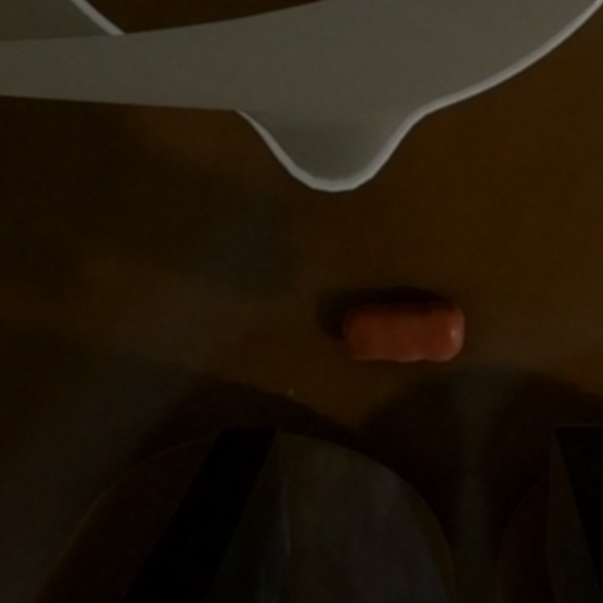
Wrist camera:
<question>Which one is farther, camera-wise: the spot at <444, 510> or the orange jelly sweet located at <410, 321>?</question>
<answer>spot at <444, 510></answer>
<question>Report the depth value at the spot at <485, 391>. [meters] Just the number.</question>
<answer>0.123</answer>
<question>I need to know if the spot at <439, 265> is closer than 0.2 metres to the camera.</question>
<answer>Yep</answer>
